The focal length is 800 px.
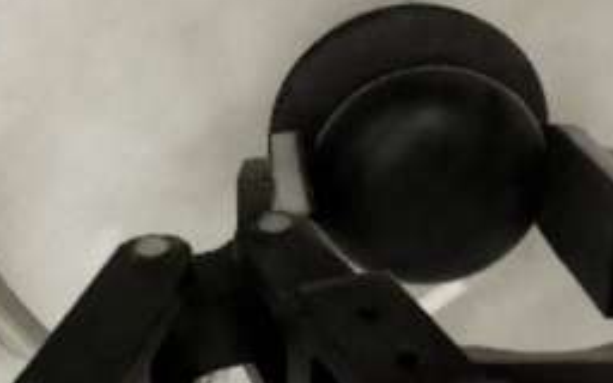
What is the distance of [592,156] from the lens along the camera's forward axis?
0.15m

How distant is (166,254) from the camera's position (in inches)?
4.44

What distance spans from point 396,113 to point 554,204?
37 millimetres

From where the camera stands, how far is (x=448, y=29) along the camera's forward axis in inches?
6.36

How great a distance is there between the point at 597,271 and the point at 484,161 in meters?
0.03

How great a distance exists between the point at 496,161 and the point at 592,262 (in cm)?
2.3

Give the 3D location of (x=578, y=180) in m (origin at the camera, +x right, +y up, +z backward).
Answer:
(0.047, 0.002, -0.149)

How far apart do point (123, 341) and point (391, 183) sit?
6.7 cm

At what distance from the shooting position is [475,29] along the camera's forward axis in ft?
0.54

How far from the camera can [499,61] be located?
0.541 feet

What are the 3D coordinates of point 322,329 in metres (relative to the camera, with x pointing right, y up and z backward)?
(0.002, -0.015, -0.091)

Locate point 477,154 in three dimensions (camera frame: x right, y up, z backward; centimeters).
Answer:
(3.0, 0.7, -14.7)

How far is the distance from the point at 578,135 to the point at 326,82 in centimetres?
4.8

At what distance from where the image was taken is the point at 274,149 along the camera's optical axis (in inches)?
5.94

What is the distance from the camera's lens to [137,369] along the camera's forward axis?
3.72 inches

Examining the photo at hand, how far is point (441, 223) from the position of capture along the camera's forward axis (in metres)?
0.15

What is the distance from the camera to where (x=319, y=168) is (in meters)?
0.15
